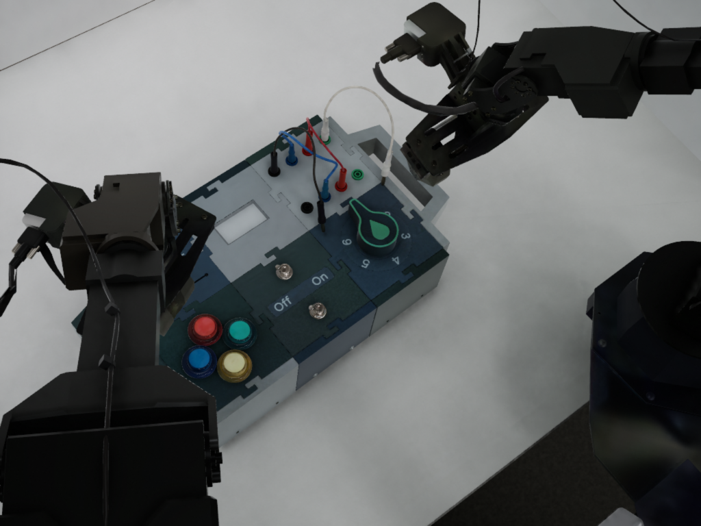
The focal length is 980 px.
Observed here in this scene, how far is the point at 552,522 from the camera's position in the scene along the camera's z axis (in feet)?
5.666

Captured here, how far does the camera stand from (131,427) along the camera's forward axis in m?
0.451

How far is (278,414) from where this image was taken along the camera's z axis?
39.51 inches

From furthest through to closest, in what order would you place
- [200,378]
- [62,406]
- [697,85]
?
[200,378] > [697,85] > [62,406]

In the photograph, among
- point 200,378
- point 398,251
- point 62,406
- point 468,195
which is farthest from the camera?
point 468,195

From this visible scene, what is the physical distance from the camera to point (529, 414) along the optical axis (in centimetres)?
102.9

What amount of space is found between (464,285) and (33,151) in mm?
515

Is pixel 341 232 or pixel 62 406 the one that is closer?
pixel 62 406

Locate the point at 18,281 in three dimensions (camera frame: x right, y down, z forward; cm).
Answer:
(-35.6, 1.9, 104.6)

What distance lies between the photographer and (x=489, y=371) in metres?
1.047

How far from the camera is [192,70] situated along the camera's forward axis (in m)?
1.195

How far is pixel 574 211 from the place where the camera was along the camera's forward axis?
1.150 metres

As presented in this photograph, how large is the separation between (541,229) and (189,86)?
0.454m

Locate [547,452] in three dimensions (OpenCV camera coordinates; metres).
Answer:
(0.361, 0.346, 1.786)

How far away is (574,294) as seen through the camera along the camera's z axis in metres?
1.099

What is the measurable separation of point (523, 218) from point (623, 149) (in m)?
0.169

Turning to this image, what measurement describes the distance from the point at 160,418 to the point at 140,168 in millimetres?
687

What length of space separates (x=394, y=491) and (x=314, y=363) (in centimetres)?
15.1

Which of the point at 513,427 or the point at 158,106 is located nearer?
the point at 513,427

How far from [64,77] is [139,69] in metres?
0.088

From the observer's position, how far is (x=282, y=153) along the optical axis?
105.5 cm

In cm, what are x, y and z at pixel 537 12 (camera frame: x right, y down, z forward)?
(24.6, -33.0, 128.9)

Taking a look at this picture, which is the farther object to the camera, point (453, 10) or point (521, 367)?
point (453, 10)
